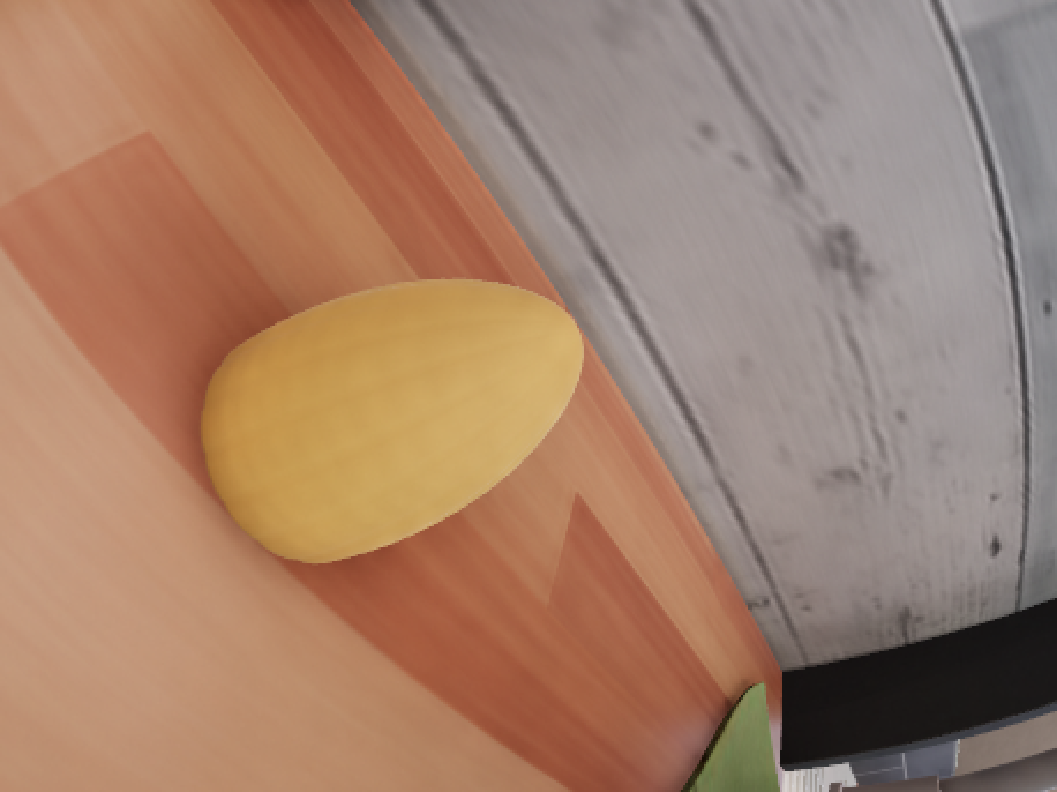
How far does the camera sit from the yellow egg-shaped toy in millimetres? Number only. 55
Say the depth of the tap spout. (Unit: millimetres) Number only. 204
is the yellow egg-shaped toy thinner than 41 millimeters across yes
